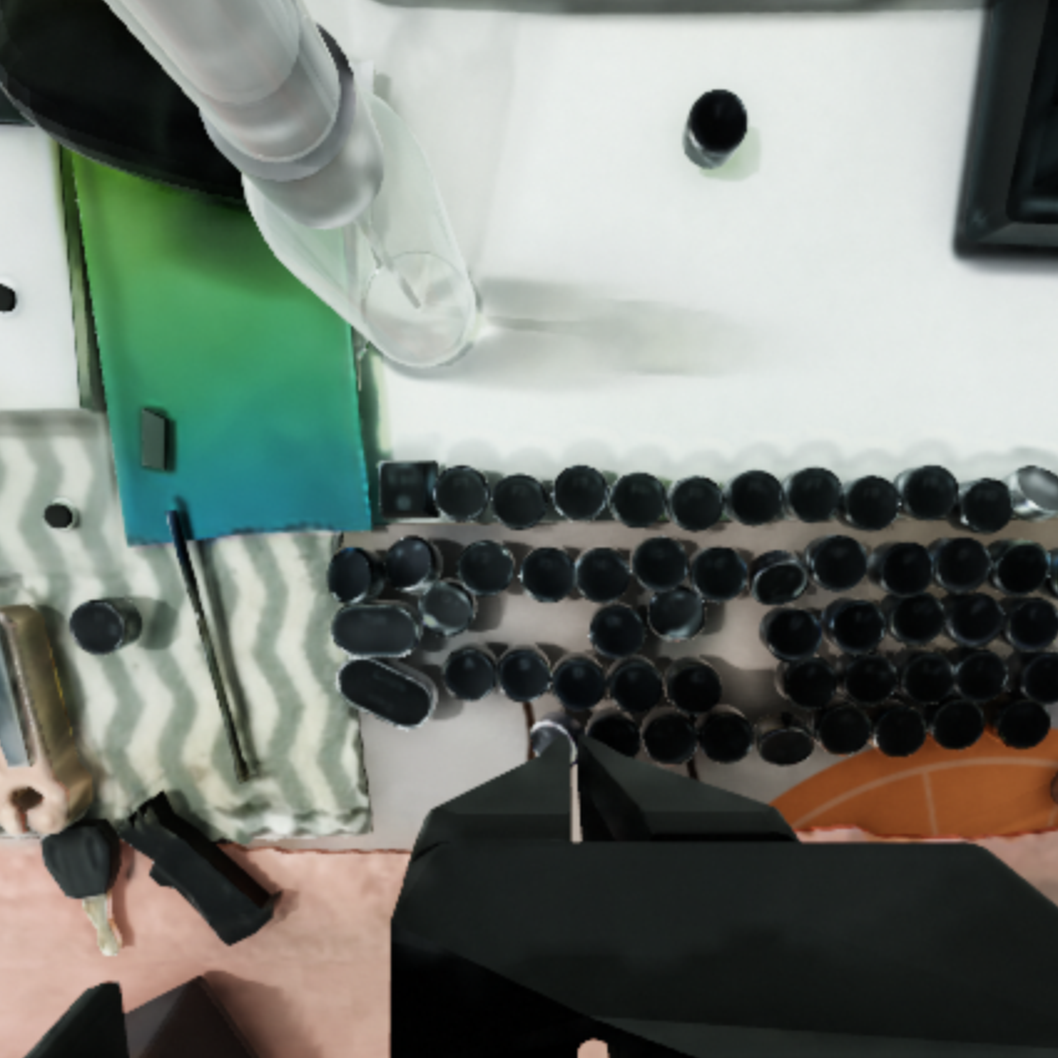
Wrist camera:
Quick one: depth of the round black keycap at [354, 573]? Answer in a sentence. I'd say 137 mm.
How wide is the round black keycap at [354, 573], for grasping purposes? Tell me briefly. Looks like 18 mm.
